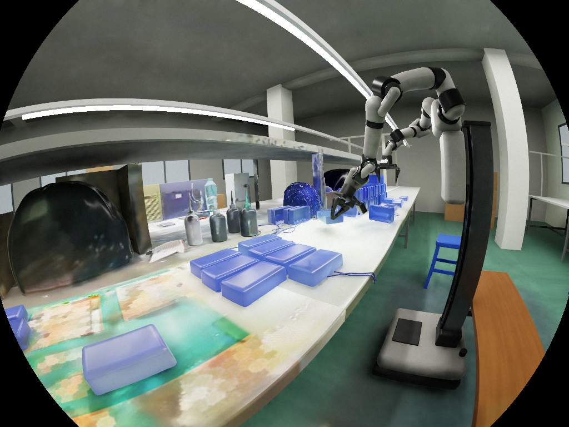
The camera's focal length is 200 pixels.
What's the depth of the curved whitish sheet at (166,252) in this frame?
Approximately 616 mm.

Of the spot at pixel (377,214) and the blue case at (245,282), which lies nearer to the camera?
The blue case at (245,282).

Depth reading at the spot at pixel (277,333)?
Approximately 280 mm.

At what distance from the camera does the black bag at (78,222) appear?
Approximately 370 mm.

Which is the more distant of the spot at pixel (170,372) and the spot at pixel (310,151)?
The spot at pixel (310,151).

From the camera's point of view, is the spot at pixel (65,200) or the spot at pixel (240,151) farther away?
The spot at pixel (240,151).

